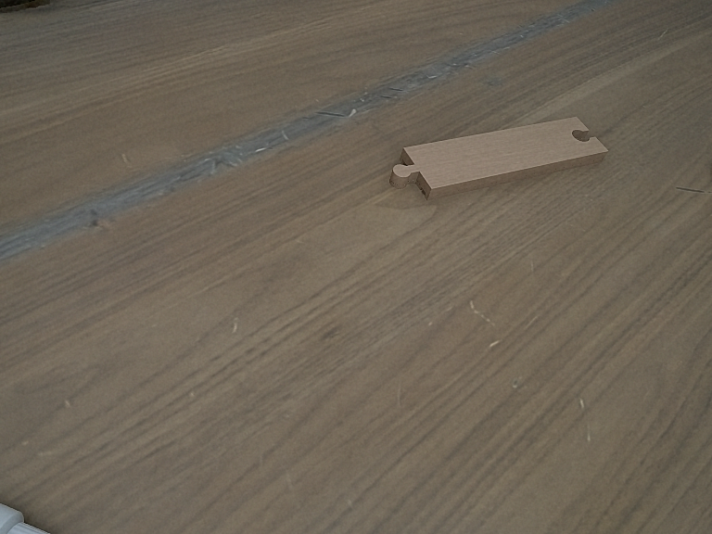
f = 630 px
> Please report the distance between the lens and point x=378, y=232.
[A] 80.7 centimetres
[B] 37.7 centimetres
B
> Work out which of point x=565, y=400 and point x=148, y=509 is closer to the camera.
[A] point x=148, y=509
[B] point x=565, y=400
A
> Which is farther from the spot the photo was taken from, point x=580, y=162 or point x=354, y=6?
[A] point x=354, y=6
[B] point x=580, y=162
A
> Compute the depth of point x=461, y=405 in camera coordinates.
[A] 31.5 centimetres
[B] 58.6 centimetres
A
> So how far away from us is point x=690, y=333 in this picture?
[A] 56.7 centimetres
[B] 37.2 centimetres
B
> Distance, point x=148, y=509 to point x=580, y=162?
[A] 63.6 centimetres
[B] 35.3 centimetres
B
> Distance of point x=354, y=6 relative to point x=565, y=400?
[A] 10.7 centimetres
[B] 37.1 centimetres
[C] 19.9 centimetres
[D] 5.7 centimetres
B
